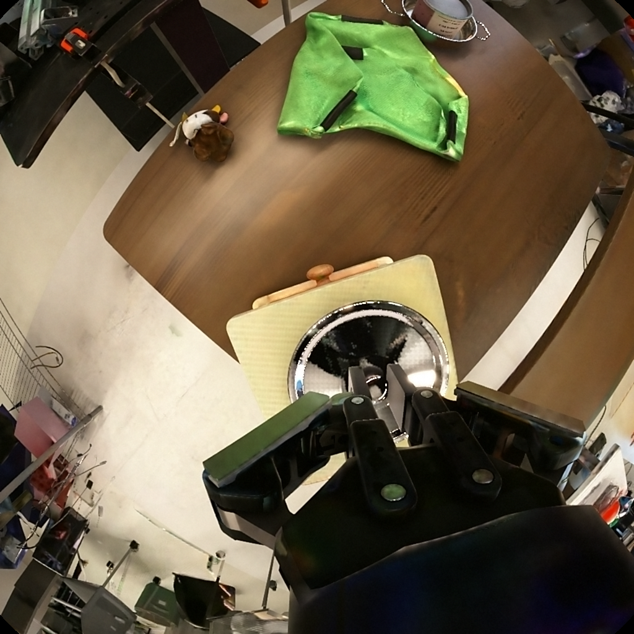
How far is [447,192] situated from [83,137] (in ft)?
4.736

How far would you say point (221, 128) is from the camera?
239 mm

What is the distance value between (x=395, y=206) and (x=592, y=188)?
33.6cm

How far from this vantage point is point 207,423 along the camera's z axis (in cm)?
111.7

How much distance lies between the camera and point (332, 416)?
0.391ft

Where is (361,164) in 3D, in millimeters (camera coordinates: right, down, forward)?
(45, -157, 278)

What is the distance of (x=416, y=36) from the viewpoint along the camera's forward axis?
0.766 ft

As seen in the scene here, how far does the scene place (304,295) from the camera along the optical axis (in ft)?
0.634

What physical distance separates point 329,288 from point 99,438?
5.205ft

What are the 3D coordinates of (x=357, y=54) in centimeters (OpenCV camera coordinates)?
(4.5, -29.2, 24.2)

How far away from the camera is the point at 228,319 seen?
12.10 inches

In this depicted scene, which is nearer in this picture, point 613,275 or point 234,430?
point 613,275

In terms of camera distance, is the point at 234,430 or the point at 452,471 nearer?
the point at 452,471

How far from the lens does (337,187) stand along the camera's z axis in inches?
11.14

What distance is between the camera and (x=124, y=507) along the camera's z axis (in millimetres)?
1248

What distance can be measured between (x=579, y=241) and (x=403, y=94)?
52.72 inches

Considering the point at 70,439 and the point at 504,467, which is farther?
the point at 70,439
